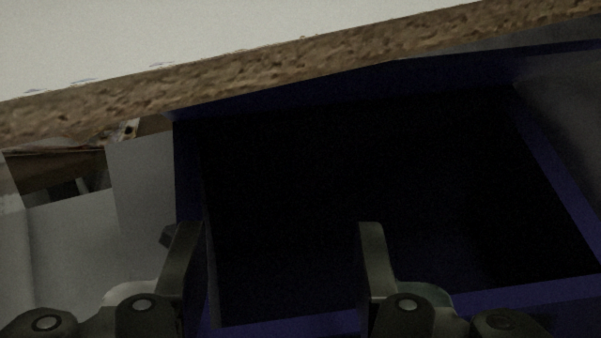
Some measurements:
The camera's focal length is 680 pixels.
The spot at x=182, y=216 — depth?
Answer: around 29.3 cm
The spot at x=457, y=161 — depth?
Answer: around 37.9 cm
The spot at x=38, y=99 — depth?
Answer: around 14.9 cm
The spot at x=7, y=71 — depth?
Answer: around 15.4 cm
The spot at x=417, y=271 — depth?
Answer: around 39.1 cm
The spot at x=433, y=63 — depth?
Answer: around 21.6 cm
